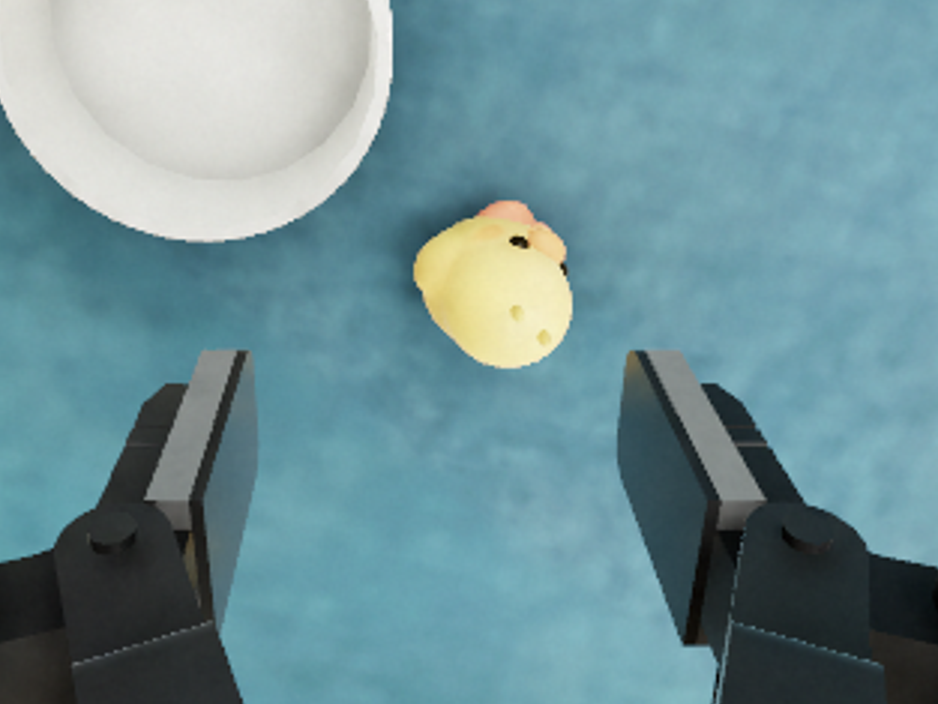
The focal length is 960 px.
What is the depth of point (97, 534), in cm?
9.8
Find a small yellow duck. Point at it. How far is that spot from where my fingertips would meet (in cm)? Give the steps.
Where the fingertips would meet: at (439, 412), depth ≈ 14.3 cm
Small yellow duck: at (504, 280), depth ≈ 19.9 cm
Forward = object depth - fingertip depth = 19.9 - 14.3 = 5.6 cm
Right of the fingertips ≈ 1.6 cm
Down from the fingertips ≈ -1.9 cm
Total distance = √(forward² + right² + down²) = √(5.6² + 1.6² + (-1.9)²) = 6.1 cm
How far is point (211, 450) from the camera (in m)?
0.116
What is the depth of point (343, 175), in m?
0.182
